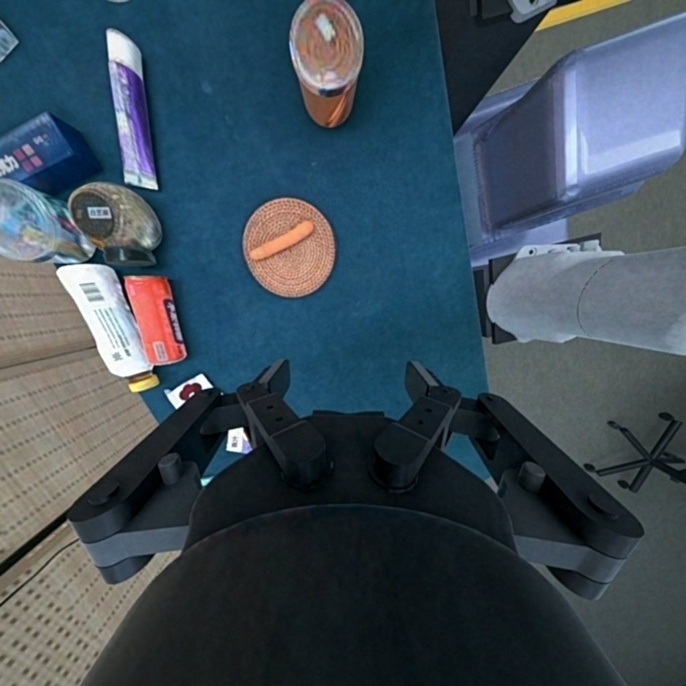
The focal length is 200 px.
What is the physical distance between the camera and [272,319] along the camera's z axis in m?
0.390

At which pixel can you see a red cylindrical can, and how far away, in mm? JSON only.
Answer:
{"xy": [155, 309], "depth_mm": 331}

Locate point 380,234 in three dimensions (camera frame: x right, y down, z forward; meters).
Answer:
(0.068, -0.196, 0.359)

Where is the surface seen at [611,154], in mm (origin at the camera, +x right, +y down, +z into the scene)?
(427, -299, 316)

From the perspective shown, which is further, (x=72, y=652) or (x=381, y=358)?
(x=72, y=652)

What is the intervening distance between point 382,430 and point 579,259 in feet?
1.357

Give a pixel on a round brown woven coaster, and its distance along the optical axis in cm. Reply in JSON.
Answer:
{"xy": [301, 260], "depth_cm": 35.9}

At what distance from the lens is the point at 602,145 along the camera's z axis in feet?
1.026

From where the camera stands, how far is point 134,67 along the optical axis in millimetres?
276

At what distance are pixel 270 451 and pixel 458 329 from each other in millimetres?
436

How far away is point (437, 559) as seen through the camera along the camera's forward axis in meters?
0.021

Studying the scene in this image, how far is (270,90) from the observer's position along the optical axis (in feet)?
0.998

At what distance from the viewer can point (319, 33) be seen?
9.44 inches

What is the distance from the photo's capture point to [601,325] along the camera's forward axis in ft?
0.796

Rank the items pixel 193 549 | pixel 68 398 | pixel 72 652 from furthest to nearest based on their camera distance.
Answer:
pixel 68 398, pixel 72 652, pixel 193 549

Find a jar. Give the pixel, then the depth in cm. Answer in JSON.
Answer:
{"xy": [110, 219], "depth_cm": 28.0}

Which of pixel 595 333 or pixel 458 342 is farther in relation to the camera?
pixel 458 342

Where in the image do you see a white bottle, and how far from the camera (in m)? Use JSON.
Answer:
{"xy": [87, 287], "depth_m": 0.311}

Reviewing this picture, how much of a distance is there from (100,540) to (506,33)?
705 millimetres

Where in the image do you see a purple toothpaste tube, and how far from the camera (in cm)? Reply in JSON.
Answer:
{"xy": [128, 98], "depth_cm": 27.9}

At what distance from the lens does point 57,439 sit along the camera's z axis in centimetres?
62.8

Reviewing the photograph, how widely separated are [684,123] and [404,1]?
0.468m
